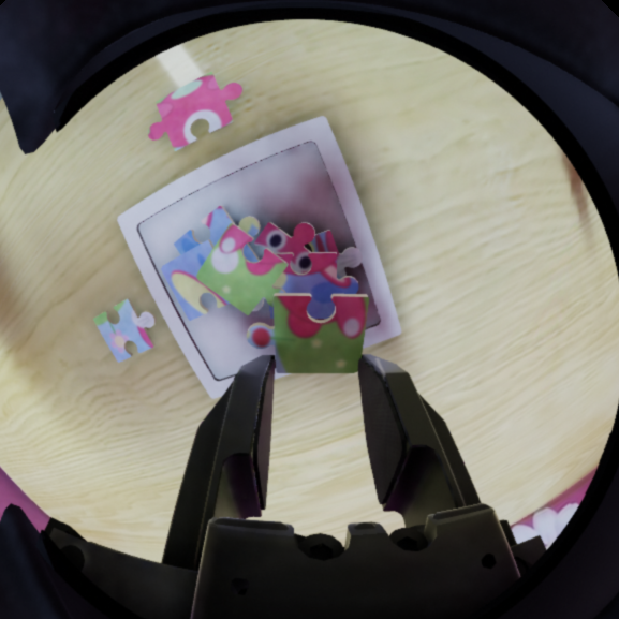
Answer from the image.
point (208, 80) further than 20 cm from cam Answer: no
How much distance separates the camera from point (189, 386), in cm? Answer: 16.0 cm
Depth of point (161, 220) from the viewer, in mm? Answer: 126 mm
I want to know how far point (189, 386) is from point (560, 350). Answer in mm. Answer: 248 mm
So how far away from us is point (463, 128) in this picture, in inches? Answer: 4.6 in
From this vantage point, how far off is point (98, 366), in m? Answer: 0.155 m
